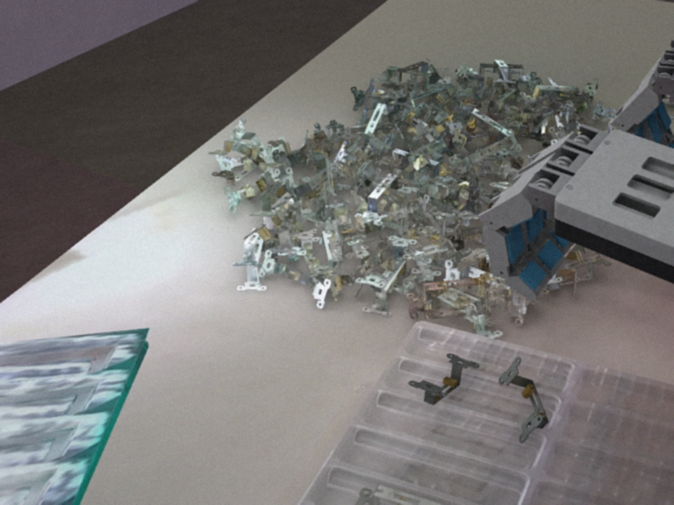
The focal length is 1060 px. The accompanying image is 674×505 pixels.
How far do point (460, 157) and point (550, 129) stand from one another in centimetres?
15.9

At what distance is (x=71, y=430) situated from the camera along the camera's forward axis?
0.793 metres

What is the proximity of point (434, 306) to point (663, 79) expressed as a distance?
13.38 inches

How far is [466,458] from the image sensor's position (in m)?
0.887

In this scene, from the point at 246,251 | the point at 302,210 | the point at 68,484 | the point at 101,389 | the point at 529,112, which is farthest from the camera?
the point at 529,112

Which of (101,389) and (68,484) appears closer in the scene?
(68,484)

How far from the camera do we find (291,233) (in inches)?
50.35

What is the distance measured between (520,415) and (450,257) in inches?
12.38

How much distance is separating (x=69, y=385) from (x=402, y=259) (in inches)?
19.22

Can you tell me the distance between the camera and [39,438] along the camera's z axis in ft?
2.591

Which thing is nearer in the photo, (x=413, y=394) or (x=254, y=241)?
(x=413, y=394)

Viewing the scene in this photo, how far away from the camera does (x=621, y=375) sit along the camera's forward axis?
38.17 inches

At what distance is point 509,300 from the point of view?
3.840 ft

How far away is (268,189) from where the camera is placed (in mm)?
1343

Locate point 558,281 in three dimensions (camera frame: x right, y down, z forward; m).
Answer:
(0.243, 0.032, 1.160)

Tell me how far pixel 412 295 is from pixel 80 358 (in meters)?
0.386

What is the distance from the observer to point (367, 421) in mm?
942

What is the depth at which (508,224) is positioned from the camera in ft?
2.870

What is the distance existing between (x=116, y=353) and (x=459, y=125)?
750 millimetres

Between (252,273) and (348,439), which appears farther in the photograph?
(252,273)

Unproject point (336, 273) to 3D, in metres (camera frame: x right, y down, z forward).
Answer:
(-0.001, 0.025, 1.229)

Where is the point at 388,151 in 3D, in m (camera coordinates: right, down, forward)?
(0.072, -0.142, 1.478)

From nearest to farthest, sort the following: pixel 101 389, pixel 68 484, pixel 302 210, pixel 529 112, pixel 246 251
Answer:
pixel 68 484, pixel 101 389, pixel 246 251, pixel 302 210, pixel 529 112
